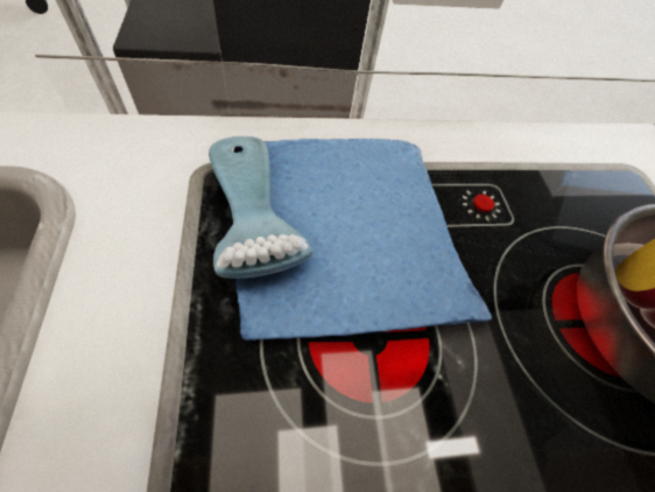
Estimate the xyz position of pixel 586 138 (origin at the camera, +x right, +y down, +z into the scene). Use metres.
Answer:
(0.180, -0.075, 0.249)

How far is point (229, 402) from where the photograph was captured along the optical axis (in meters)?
0.136

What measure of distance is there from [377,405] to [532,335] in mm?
79

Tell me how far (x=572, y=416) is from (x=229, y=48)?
0.384 m

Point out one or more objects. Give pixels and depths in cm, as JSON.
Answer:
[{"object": "light blue utensil", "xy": [246, 187], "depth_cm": 17.9}]

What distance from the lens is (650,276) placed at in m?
0.152

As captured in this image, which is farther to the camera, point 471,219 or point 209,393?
point 471,219

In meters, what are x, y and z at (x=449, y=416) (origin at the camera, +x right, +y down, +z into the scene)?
(0.047, 0.066, 0.141)

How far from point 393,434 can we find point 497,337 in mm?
63

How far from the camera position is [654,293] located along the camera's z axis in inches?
5.76

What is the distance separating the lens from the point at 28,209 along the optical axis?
18.9 centimetres

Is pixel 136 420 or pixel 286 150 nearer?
pixel 136 420

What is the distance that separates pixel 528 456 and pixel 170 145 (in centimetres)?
22.5

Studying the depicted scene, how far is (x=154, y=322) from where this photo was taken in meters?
0.153

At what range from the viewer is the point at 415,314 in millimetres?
157

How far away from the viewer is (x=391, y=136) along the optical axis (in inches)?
9.04

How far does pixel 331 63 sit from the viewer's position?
37.4cm

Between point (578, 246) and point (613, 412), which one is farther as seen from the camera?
point (578, 246)
